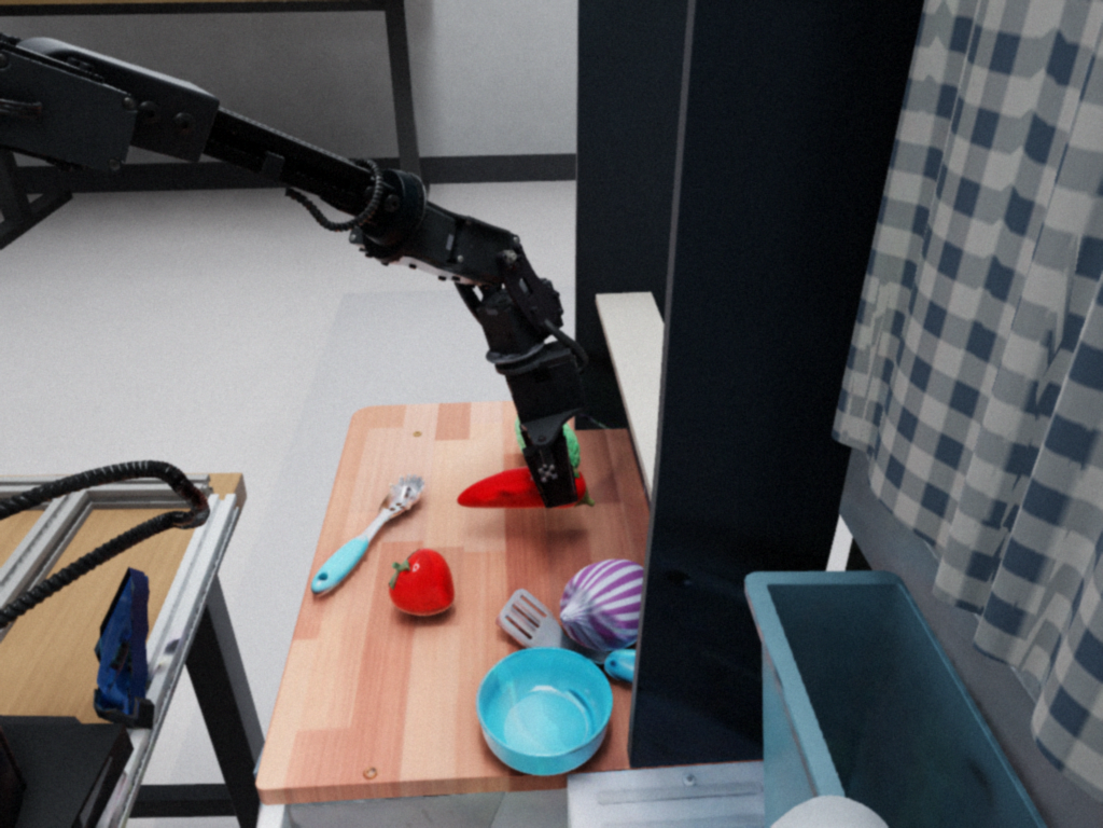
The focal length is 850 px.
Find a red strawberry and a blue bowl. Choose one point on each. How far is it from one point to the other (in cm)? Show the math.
Red strawberry: pixel (413, 585), depth ~ 51.8 cm
Blue bowl: pixel (545, 729), depth ~ 46.6 cm
Offset in the image plane ~ 10.6 cm
Depth offset = 51.8 - 46.6 = 5.2 cm
Total distance = sqrt(offset in the image plane**2 + depth offset**2) = sqrt(10.6**2 + 5.2**2) = 11.8 cm
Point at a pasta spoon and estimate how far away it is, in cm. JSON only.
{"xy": [400, 500], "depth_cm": 64.3}
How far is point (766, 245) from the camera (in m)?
0.301
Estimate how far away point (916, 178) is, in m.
0.264
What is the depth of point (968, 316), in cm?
23.5
